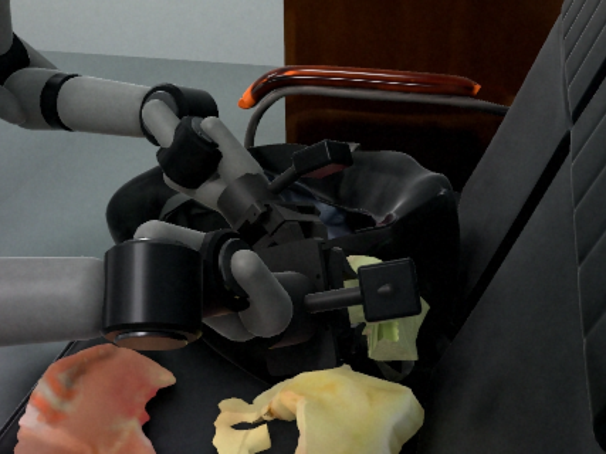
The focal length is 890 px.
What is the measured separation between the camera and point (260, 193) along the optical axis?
32.99 inches

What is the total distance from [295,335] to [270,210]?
17.8 cm

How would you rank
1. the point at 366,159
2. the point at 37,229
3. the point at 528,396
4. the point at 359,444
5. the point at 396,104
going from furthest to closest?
the point at 37,229
the point at 396,104
the point at 366,159
the point at 359,444
the point at 528,396

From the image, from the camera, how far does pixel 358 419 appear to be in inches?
37.50

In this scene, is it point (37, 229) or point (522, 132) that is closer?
point (522, 132)

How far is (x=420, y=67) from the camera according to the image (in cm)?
164.1

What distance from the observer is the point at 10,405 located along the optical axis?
173.9cm

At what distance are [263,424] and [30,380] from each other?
3.135 ft

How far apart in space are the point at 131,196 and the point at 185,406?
405 millimetres

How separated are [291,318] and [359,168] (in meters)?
0.765

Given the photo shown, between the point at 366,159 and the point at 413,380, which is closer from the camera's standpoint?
the point at 413,380

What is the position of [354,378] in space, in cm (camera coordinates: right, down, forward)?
(5.7, 17.0, 99.9)

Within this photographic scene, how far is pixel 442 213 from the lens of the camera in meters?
1.106

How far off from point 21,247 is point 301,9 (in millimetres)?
1069

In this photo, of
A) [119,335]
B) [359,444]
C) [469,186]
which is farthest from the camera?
[469,186]

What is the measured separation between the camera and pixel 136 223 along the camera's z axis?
129.5 cm

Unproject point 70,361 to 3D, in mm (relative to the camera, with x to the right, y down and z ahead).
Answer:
(-281, 162, 1066)

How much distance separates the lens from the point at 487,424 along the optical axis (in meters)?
0.803

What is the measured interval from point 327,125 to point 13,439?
934 mm

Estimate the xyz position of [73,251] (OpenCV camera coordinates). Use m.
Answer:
(-0.590, 0.064, 2.263)

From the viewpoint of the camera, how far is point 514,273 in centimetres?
94.9

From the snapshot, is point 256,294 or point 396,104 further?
point 396,104

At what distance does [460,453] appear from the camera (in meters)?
0.844
